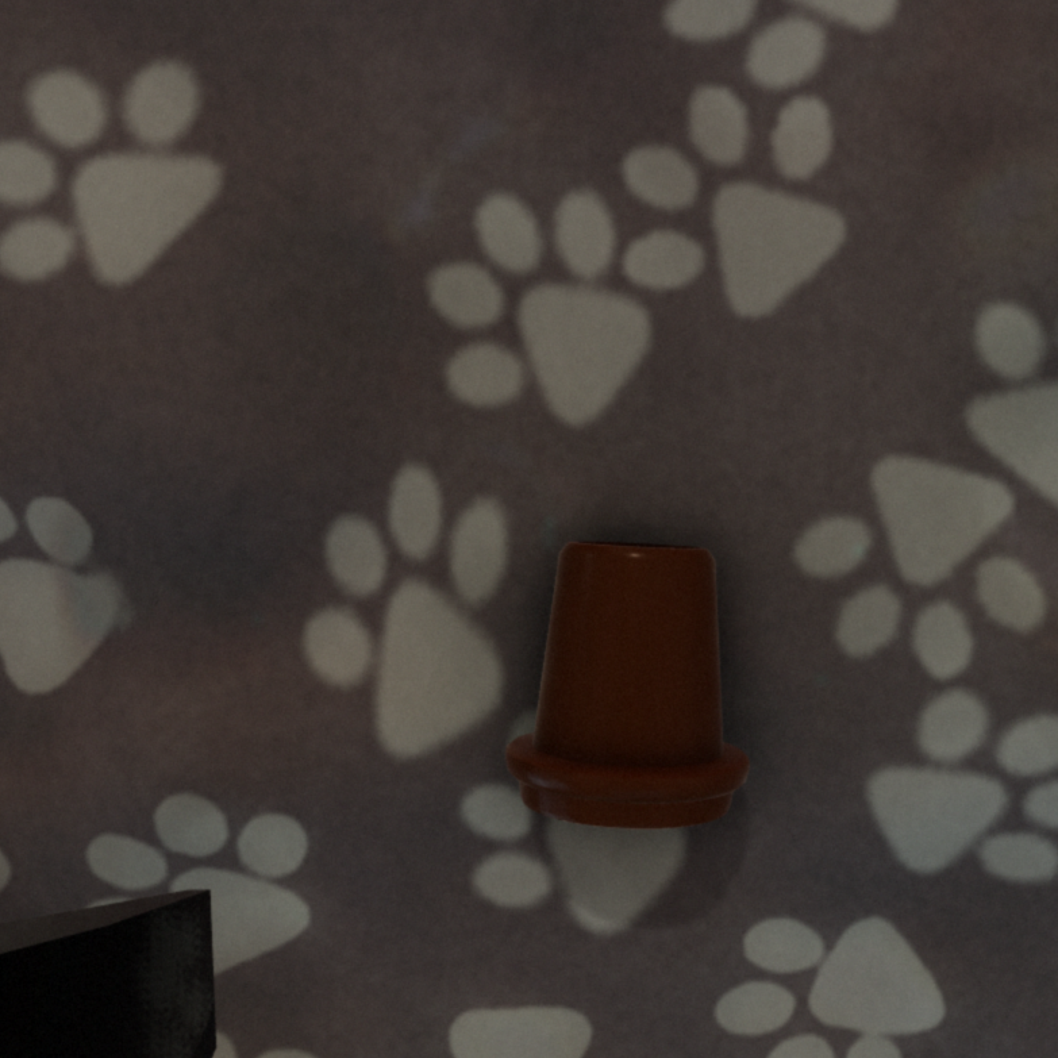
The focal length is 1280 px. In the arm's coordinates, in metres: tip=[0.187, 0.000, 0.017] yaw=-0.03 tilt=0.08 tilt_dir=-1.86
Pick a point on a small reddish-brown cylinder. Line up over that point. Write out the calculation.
Small reddish-brown cylinder: pixel (647, 601)
Going straight down, the gripper lands at: (662, 574)
Offset right in the picture: about -0.002 m
Offset up in the picture: about -0.003 m
Picture right, in the arm's axes = (cos(yaw), sin(yaw)) = (cos(-0.03), sin(-0.03)) = (1.000, -0.030)
Picture up, in the arm's axes = (-sin(yaw), cos(yaw)) = (0.030, 1.000)
Move = offset right * picture right + offset up * picture up = -0.002 * (1.000, -0.030) + (-0.003) * (0.030, 1.000) = (-0.002, -0.003) m
Goal = tip + move = (0.187, 0.000) + (-0.002, -0.003) = (0.185, -0.003) m
Length of the move = sqrt((-0.002)^2 + (-0.003)^2) = 0.004 m
Lined up before the move (within 0.02 m)? 0.004 < 0.02, so yes
